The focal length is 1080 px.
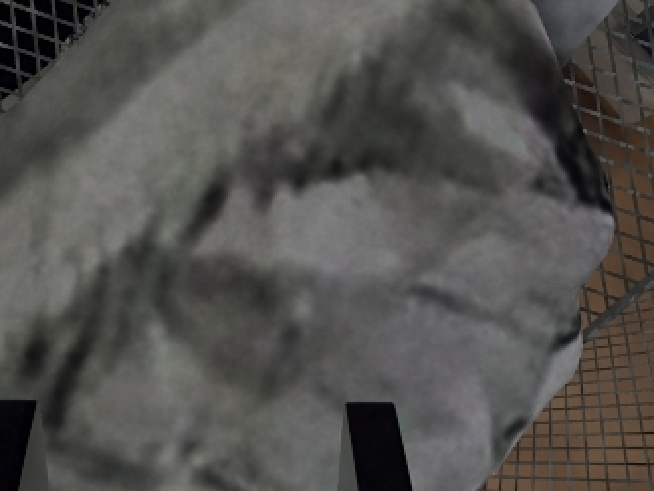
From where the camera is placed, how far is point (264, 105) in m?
0.217

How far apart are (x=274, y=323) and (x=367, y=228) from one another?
27 mm

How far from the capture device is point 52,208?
211mm

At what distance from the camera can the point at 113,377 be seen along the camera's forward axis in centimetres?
20.7

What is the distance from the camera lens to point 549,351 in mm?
226

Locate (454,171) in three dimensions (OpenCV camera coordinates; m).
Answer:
(0.026, -0.015, 0.224)

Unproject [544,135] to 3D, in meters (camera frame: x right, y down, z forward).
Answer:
(0.045, -0.023, 0.231)

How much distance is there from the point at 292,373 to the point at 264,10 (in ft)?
0.243

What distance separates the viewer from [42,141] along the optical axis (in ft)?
0.704

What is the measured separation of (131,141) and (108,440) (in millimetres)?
59

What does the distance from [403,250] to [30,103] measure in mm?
83

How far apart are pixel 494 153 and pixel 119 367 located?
8.8 cm

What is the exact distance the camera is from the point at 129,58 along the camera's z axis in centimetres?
21.6

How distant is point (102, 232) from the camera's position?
0.693 ft

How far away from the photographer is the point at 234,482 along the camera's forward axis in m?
0.209

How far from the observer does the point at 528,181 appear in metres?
0.226

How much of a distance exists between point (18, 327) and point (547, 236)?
0.352 ft

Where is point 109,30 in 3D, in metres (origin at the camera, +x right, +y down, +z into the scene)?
(-0.045, -0.045, 0.220)
